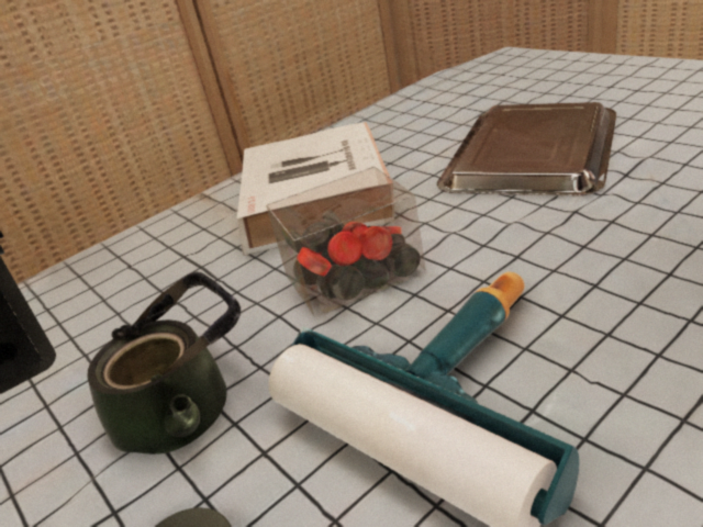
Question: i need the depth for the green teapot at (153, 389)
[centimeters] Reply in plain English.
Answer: The green teapot at (153, 389) sits about 40.4 cm away.

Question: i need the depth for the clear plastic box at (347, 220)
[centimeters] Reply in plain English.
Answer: The clear plastic box at (347, 220) sits about 49.7 cm away.

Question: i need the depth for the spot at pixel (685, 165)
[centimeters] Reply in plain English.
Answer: The spot at pixel (685, 165) sits about 63.2 cm away.

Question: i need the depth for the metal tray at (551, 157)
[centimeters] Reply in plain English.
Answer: The metal tray at (551, 157) sits about 66.8 cm away.

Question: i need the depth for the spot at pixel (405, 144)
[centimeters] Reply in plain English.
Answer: The spot at pixel (405, 144) sits about 81.9 cm away.

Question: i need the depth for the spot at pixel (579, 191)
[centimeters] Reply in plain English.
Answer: The spot at pixel (579, 191) sits about 62.4 cm away.

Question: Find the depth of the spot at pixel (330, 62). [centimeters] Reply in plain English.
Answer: Depth: 132.9 cm.

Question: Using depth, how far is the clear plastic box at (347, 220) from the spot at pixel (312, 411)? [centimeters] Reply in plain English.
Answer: Straight line: 17.0 cm.

